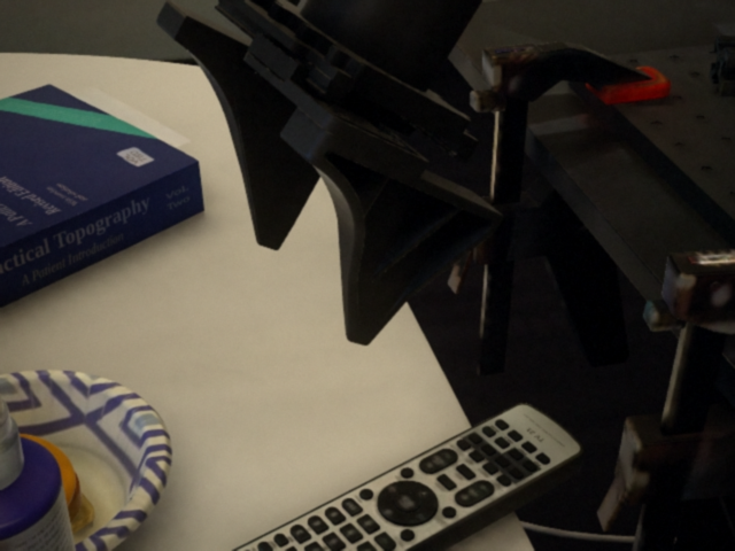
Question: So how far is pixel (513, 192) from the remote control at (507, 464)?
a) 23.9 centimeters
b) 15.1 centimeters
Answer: b

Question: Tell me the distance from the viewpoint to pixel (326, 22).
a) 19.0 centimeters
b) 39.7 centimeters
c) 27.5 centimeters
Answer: b

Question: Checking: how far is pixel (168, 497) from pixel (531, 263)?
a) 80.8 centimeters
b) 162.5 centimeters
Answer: b

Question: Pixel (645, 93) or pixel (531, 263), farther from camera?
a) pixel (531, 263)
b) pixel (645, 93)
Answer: a

